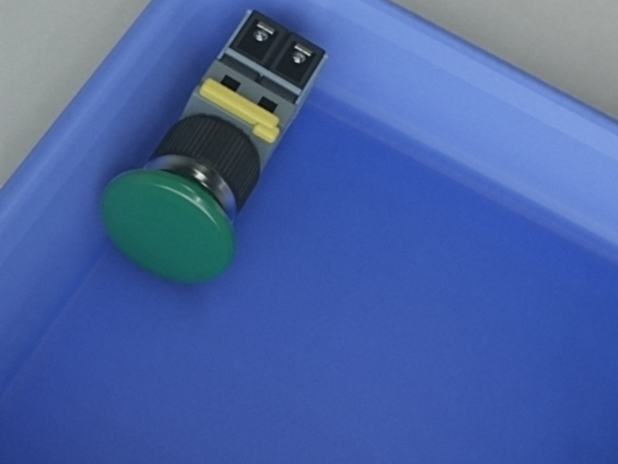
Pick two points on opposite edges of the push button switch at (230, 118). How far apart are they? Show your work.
Physical span ~ 8.3 cm
Endpoints: (143, 268), (284, 26)
Apparent span = sqrt((284 - 143)**2 + (268 - 26)**2) = 280 px
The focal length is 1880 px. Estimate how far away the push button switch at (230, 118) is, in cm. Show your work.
Depth = focal length * physical span / apparent span = 1880 * 8.3 / 280 = 55.7 cm
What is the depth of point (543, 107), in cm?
57.2
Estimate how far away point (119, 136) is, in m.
0.52
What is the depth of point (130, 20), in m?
0.58
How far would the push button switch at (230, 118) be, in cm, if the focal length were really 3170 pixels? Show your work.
Depth = focal length * physical span / apparent span = 3170 * 8.3 / 280 = 94.0 cm
